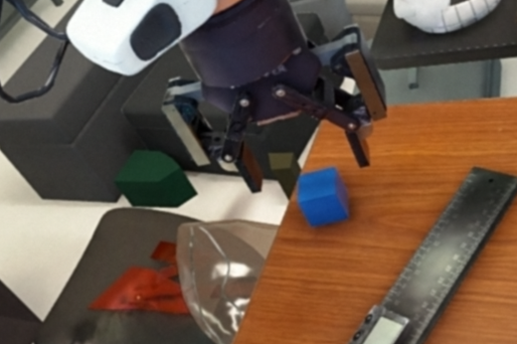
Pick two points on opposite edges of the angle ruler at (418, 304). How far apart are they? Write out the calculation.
Physical size ≈ 3.7 cm
Edge pixels: (390, 287), (439, 318)
Size in pixels = √((439 − 390)² + (318 − 287)²) = 58 px
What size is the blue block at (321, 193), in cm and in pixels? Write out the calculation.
Physical size ≈ 4.0 cm
Edge pixels: (316, 171), (329, 222)
Size in pixels = √((329 − 316)² + (222 − 171)²) = 53 px
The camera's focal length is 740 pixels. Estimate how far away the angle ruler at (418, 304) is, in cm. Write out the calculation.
Distance from the camera = focal length × physical size ÷ size in pixels = 740 × 3.7 ÷ 58 = 47.2 cm
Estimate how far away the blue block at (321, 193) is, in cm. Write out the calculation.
Distance from the camera = focal length × physical size ÷ size in pixels = 740 × 4.0 ÷ 53 = 55.8 cm
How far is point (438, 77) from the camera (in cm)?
158.1
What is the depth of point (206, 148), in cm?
52.6
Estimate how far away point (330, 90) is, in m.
0.50
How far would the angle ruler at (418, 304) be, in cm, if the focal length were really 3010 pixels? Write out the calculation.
Distance from the camera = focal length × physical size ÷ size in pixels = 3010 × 3.7 ÷ 58 = 192.0 cm
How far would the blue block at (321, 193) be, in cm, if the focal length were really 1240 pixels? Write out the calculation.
Distance from the camera = focal length × physical size ÷ size in pixels = 1240 × 4.0 ÷ 53 = 93.6 cm
